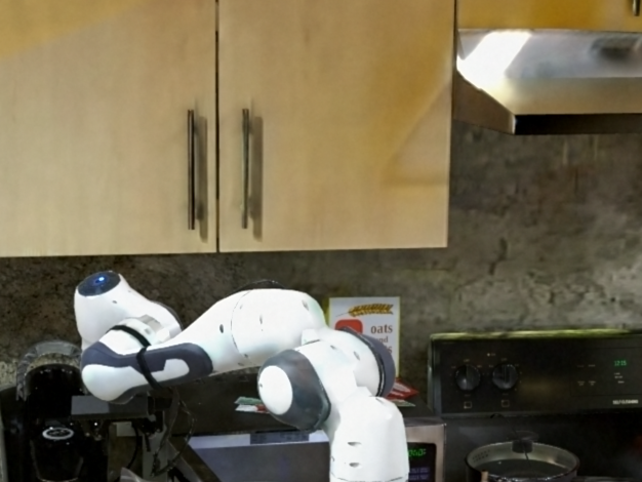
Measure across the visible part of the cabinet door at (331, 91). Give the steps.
Real span ≈ 39.4 cm
Opposite edges: (218, 91), (452, 91)
Span in the image = 452 - 218 = 234 px
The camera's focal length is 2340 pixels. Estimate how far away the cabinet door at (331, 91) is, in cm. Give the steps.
Depth = focal length * real span / span in the image = 2340 * 39.4 / 234 = 394.0 cm
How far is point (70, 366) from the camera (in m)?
4.036
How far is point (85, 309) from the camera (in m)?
3.563
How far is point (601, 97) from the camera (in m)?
3.911
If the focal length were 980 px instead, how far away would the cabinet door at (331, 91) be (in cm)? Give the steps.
Depth = focal length * real span / span in the image = 980 * 39.4 / 234 = 165.0 cm
